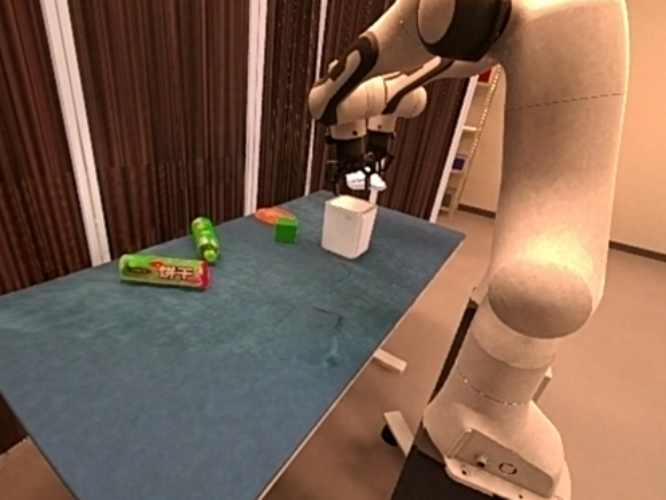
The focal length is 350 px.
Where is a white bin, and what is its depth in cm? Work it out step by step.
Location: (347, 237)
Edge pixels: (323, 230), (369, 234)
Size in pixels = √((369 − 323)² + (234 − 230)²) = 46 px
Physical size ≈ 15.5 cm
Distance = focal length × physical size / size in pixels = 350 × 15.5 / 46 = 117.9 cm
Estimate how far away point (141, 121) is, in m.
1.084
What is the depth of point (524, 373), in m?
0.456
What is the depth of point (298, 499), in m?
1.141
